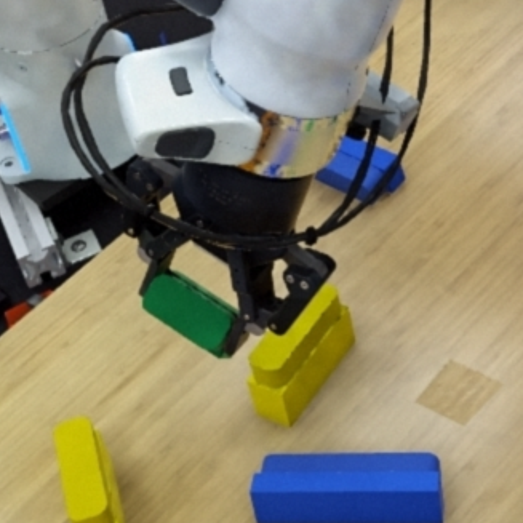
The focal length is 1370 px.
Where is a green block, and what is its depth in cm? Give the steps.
Position in the image: (200, 315)
Opposite edges: (151, 283), (228, 334)
Size in pixels = √((228 - 151)² + (334 - 283)²) = 92 px
Actual size ≈ 6.1 cm
Distance from the camera = focal length × actual size / size in pixels = 1370 × 6.1 / 92 = 90.8 cm
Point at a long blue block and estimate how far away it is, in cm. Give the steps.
Position in the image: (343, 496)
Opposite edges: (251, 488), (441, 488)
Size in pixels = 441 - 251 = 190 px
Actual size ≈ 12.8 cm
Distance from the camera = focal length × actual size / size in pixels = 1370 × 12.8 / 190 = 92.3 cm
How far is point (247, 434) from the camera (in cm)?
101.8
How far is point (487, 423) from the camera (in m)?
0.973
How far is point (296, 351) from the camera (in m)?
0.992
